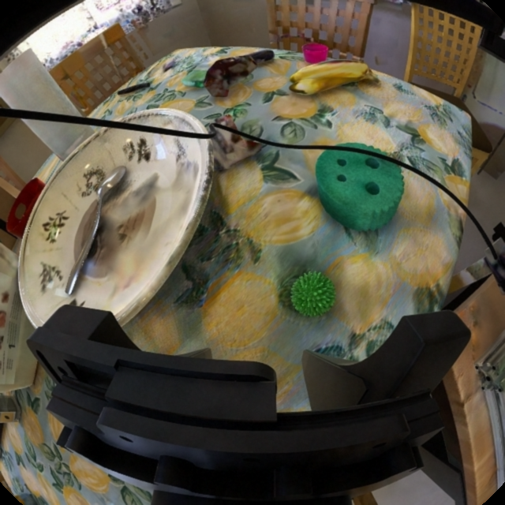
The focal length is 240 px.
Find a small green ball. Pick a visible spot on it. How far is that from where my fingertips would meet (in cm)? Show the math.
Where the fingertips would meet: at (256, 354), depth: about 15.0 cm
Small green ball: at (304, 289), depth: about 18.5 cm
Ahead = object depth - fingertip depth = 18.5 - 15.0 = 3.5 cm
Right of the fingertips: about 3.9 cm
Down from the fingertips: about -4.0 cm
Distance = sqrt(ahead^2 + right^2 + down^2) = sqrt(3.5^2 + 3.9^2 + (-4.0)^2) = 6.6 cm
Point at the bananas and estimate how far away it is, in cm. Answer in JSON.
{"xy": [331, 74], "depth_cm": 29.5}
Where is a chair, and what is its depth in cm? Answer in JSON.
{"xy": [59, 72], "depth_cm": 48.1}
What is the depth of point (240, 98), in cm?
35.6
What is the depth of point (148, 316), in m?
0.233
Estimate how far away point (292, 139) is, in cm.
29.2
